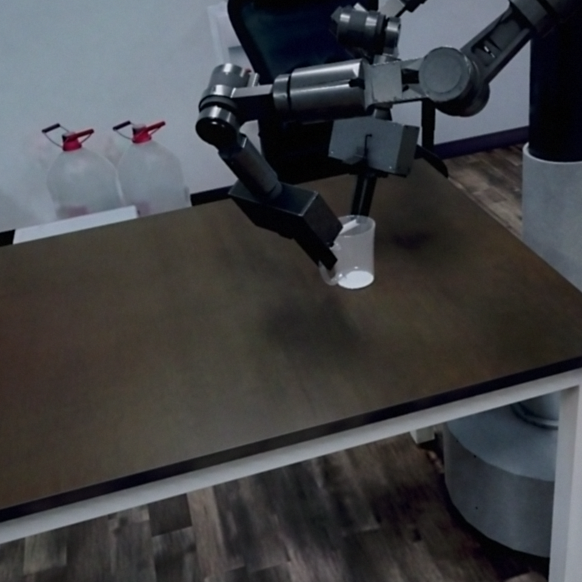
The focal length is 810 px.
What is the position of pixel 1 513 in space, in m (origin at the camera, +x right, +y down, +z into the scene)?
(-0.355, 0.273, 1.003)

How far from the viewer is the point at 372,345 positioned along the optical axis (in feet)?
3.938

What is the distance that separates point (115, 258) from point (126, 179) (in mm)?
1687

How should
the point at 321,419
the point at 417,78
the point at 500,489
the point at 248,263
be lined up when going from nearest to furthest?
1. the point at 417,78
2. the point at 321,419
3. the point at 248,263
4. the point at 500,489

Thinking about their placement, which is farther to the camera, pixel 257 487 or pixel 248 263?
pixel 257 487

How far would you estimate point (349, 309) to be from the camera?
4.265 ft

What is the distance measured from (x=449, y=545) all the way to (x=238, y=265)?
2.813 ft

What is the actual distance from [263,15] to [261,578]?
6.205 feet

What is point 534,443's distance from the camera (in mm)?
1686

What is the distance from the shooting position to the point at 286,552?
189.0 cm

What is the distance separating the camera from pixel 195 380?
118.4cm

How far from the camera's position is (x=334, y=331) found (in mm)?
1248

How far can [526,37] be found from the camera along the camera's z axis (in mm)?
996

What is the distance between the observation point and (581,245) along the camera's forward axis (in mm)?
1513

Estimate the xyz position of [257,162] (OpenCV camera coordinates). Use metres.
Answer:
(-0.046, -0.178, 1.125)

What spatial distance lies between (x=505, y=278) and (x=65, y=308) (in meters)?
0.756

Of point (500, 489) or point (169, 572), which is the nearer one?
point (500, 489)
